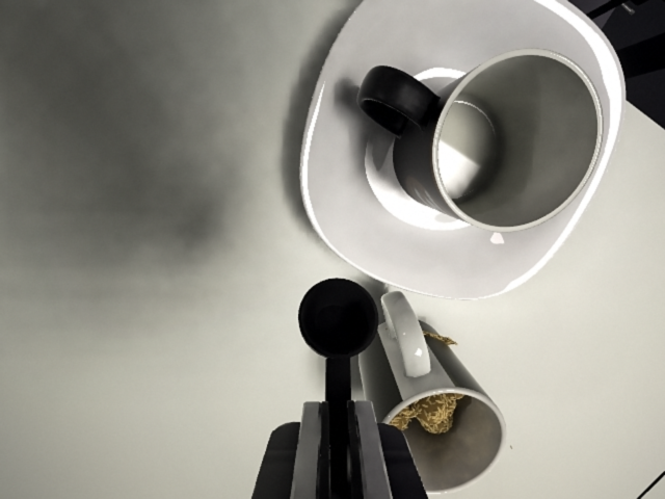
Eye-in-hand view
### Please tell me the depth of the mug at [539, 129] as seen from the camera. [millimetres] Just the number.
196

### The surface at [175, 114] and the surface at [630, 194]: how much farther off is the second one? [millimetres] Just the number.
36

### Give me the depth of the surface at [96, 122]. [millimetres] Just the number.
228

### From the viewpoint of this shot, is the surface at [443, 148] under 100 mm away? (yes/no)
No.

### How far is the surface at [95, 403] from me, looking through this camera? [millimetres] Just the number.
291

### In this picture, how far from the camera is the surface at [389, 85]? [millimetres] Just the number.
156

